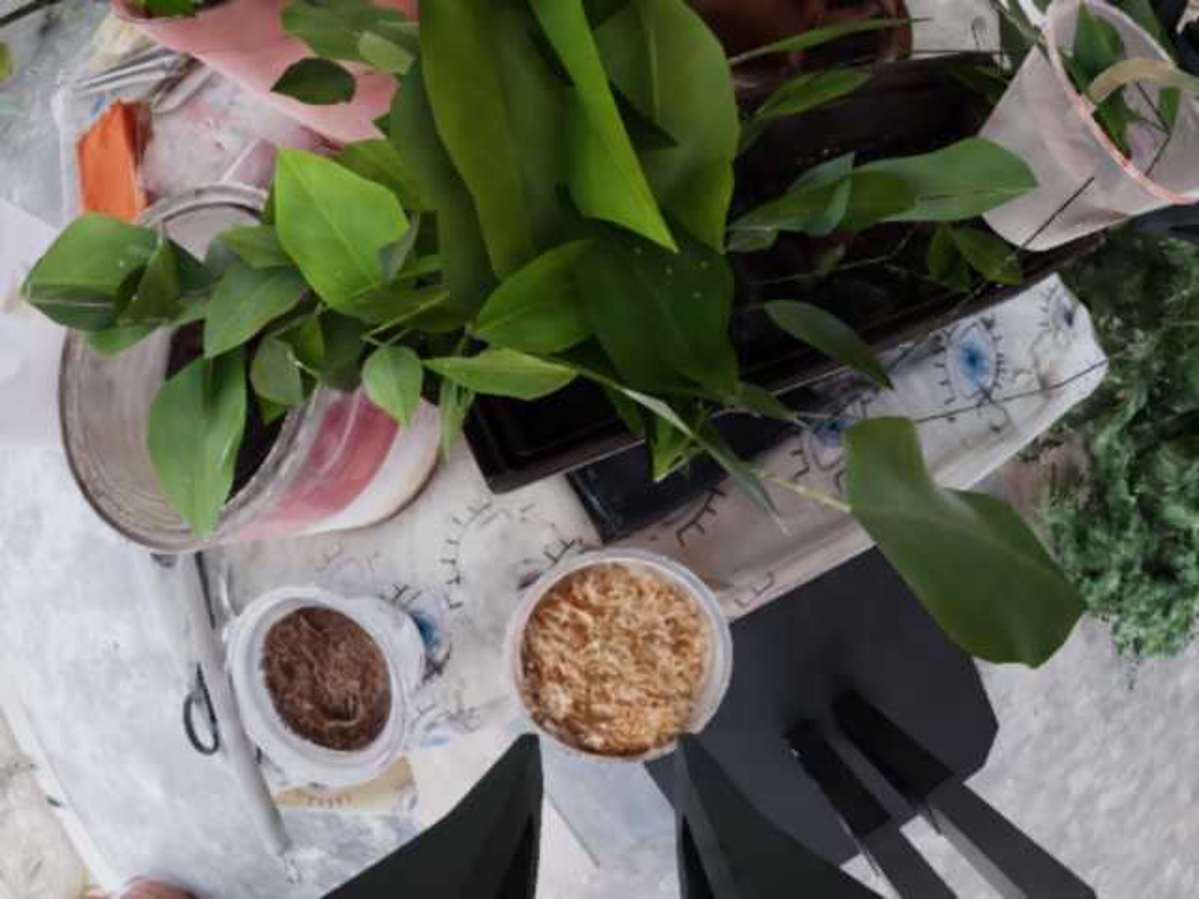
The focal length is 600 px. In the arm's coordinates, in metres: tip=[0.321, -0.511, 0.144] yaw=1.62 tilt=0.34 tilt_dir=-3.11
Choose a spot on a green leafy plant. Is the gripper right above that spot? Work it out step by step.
Green leafy plant: at (523, 143)
Going straight down, the gripper lands at: (610, 583)
Offset right in the image ~ -0.019 m
Offset up in the image ~ 0.136 m
Image right, in the arm's axes = (cos(yaw), sin(yaw)) = (cos(1.62), sin(1.62)) = (-0.049, 0.999)
Image up, in the arm's axes = (-sin(yaw), cos(yaw)) = (-0.999, -0.049)
Move = offset right * image right + offset up * image up = -0.019 * (-0.049, 0.999) + 0.136 * (-0.999, -0.049) = (-0.135, -0.026) m
New position = tip + move = (0.321, -0.511) + (-0.135, -0.026) = (0.186, -0.537) m
Length of the move = sqrt((-0.135)**2 + (-0.026)**2) = 0.137 m
Lined up (within 0.02 m)? 0.137 >= 0.02, so no
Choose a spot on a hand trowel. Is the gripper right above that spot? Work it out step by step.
Hand trowel: at (250, 776)
Going straight down, the gripper lands at: (610, 583)
Offset right in the image ~ -0.185 m
Offset up in the image ~ -0.101 m
Image right, in the arm's axes = (cos(yaw), sin(yaw)) = (cos(1.62), sin(1.62)) = (-0.049, 0.999)
Image up, in the arm's axes = (-sin(yaw), cos(yaw)) = (-0.999, -0.049)
Move = offset right * image right + offset up * image up = -0.185 * (-0.049, 0.999) + (-0.101) * (-0.999, -0.049) = (0.110, -0.180) m
New position = tip + move = (0.321, -0.511) + (0.110, -0.180) = (0.431, -0.691) m
Length of the move = sqrt(0.110**2 + (-0.180)**2) = 0.211 m
Lined up (within 0.02 m)? 0.211 >= 0.02, so no
